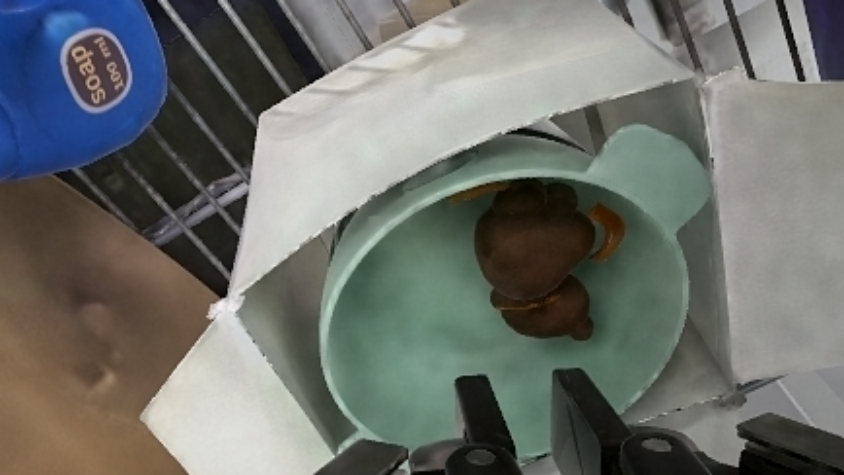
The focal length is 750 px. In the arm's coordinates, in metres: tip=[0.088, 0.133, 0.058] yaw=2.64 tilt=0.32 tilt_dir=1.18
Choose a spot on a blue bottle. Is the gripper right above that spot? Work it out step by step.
Blue bottle: at (63, 94)
Where the gripper would land: (449, 198)
Offset right in the picture ≈ -0.126 m
Offset up in the picture ≈ 0.038 m
Picture right, in the arm's axes = (cos(yaw), sin(yaw)) = (cos(2.64), sin(2.64)) = (-0.877, 0.481)
Picture up, in the arm's axes = (-sin(yaw), cos(yaw)) = (-0.481, -0.877)
Move = offset right · picture right + offset up · picture up = -0.126 · (-0.877, 0.481) + 0.038 · (-0.481, -0.877) = (0.092, -0.094) m
New position = tip + move = (0.088, 0.133) + (0.092, -0.094) = (0.180, 0.039) m
Length of the move = √(0.092² + (-0.094)²) = 0.132 m
Lined up (within 0.02 m)? 0.132 ≥ 0.02, so no
